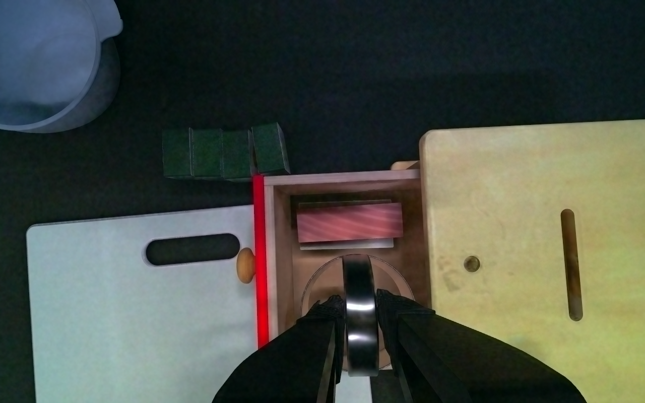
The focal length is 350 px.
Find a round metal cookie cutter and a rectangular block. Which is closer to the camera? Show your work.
Round metal cookie cutter: pixel (368, 354), depth: about 13.1 cm
Rectangular block: pixel (362, 216), depth: about 25.1 cm
Depths: 13.1 < 25.1
Answer: round metal cookie cutter
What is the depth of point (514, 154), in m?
0.189
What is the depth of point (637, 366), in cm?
18.3
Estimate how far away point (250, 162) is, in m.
0.266
